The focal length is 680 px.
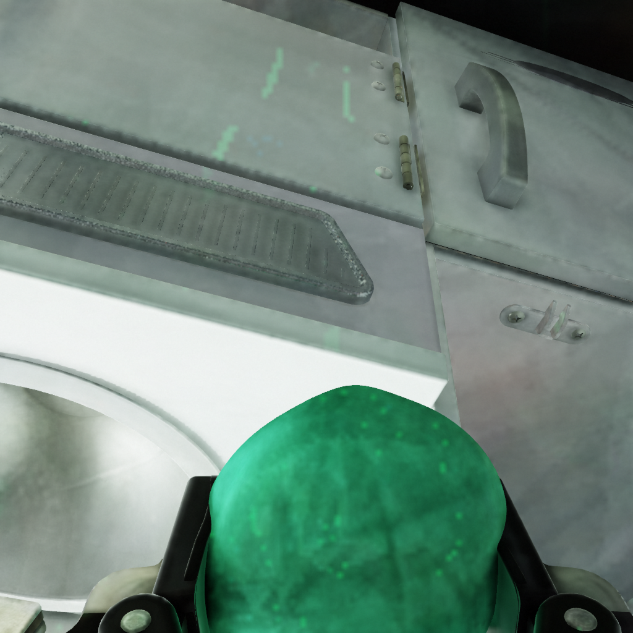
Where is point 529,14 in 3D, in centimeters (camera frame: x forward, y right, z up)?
(54.5, 17.1, 24.2)

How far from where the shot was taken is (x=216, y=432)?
22.5 centimetres

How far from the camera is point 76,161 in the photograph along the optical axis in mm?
233

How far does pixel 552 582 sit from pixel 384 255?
0.152 metres

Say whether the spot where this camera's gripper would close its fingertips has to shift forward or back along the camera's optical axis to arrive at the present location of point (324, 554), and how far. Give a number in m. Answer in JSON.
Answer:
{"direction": "back", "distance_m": 0.044}

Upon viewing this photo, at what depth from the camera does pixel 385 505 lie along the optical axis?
0.370 ft

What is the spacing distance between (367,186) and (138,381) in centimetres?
12.8

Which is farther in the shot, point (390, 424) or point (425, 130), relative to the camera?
point (425, 130)

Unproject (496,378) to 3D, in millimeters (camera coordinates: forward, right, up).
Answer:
(325, 86, -29)

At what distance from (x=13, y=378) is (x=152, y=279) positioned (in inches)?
2.17

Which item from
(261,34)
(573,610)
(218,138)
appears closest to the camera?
(573,610)

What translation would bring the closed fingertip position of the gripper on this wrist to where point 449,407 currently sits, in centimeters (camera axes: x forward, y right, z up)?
(6.2, 3.6, 1.3)

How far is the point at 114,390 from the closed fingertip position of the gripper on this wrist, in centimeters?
9.2

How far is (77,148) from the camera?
0.774 ft

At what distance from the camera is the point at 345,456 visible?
0.117 metres

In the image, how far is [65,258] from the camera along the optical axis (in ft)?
0.634

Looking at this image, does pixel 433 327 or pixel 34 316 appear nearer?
pixel 34 316

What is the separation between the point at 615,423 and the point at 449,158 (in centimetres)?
15.7

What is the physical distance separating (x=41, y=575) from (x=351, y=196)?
0.220 meters

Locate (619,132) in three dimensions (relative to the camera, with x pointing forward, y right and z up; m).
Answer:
(0.429, 0.191, 0.116)

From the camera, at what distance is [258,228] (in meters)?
0.235

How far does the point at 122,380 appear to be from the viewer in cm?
21.0

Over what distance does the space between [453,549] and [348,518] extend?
0.76 inches

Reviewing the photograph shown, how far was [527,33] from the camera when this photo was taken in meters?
0.558

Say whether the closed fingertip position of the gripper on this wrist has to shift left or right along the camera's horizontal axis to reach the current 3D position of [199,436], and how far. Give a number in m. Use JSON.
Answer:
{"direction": "left", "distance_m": 0.045}

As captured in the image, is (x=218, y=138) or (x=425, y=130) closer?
(x=218, y=138)

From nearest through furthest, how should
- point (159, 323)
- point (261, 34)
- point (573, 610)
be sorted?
point (573, 610) < point (159, 323) < point (261, 34)
